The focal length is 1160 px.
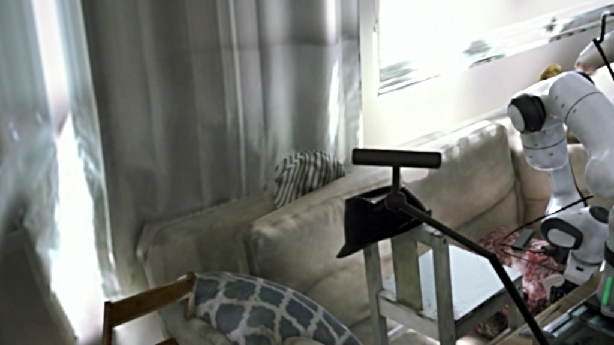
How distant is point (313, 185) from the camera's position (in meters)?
3.31

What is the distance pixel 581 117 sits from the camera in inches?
101.45

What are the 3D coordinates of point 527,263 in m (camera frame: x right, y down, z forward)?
(0.633, 0.261, 3.335)

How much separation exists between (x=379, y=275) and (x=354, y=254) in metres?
0.41

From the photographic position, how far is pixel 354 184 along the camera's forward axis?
3307 millimetres

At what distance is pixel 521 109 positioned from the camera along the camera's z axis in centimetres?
271.2

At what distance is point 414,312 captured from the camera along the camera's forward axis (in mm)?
2812

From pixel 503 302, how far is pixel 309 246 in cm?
59.4

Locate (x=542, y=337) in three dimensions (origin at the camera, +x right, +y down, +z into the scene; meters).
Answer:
(0.470, 0.330, 2.321)

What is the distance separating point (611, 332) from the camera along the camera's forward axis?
8.419ft

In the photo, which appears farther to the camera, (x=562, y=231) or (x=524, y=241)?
(x=524, y=241)

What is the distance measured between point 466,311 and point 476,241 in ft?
2.39

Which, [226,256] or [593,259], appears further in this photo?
[226,256]

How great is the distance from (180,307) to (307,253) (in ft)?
1.34

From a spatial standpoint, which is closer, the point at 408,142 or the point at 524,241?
the point at 524,241

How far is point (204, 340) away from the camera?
9.419 ft

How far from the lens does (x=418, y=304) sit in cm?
280.1
